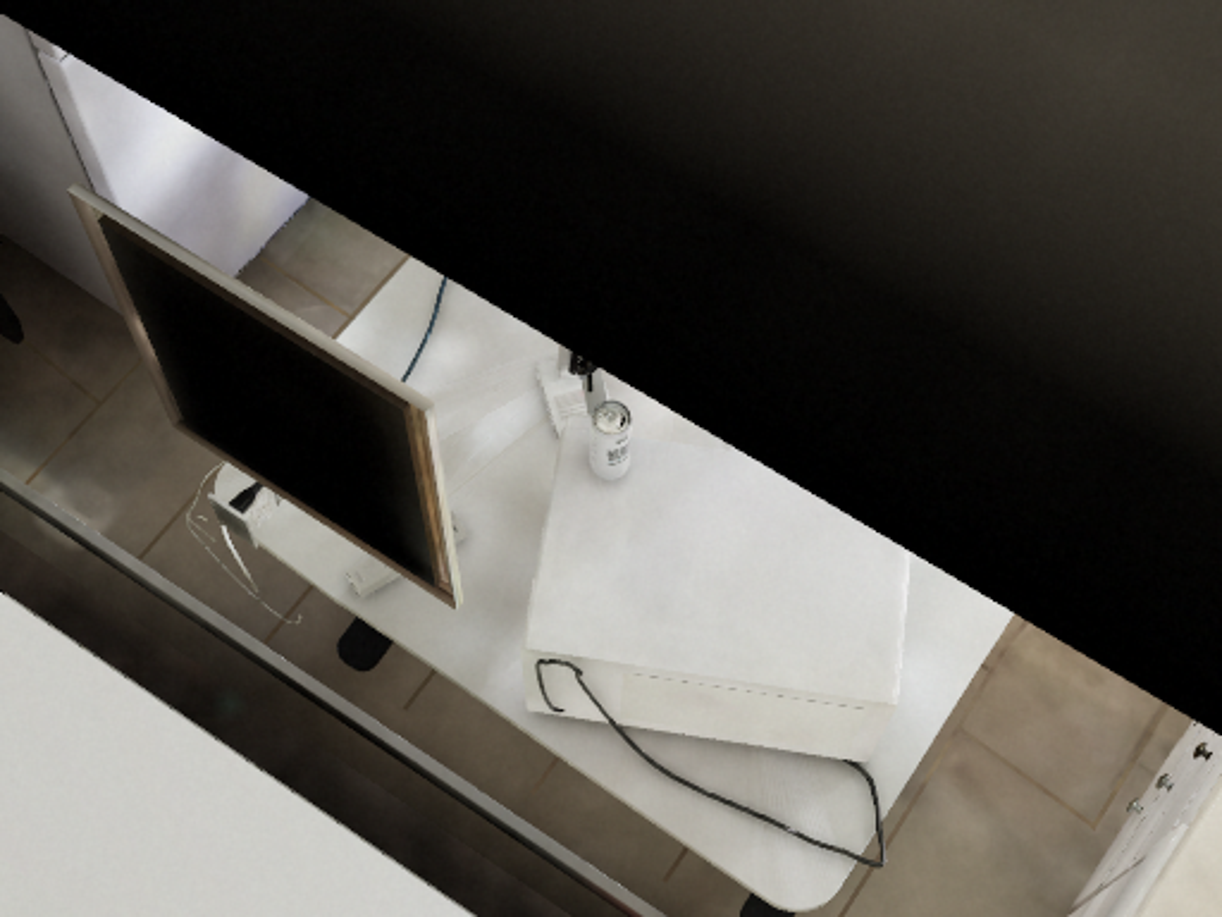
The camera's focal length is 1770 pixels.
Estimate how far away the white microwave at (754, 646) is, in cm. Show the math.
Real size ≈ 53.4 cm
Edges: (529, 593), (899, 681)
Size in the image = √((899 − 529)² + (681 − 593)²) = 380 px
Depth = focal length × real size ÷ size in the image = 1770 × 53.4 ÷ 380 = 248.7 cm
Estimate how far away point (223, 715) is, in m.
3.53
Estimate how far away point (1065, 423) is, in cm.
98.5
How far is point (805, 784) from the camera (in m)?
2.73
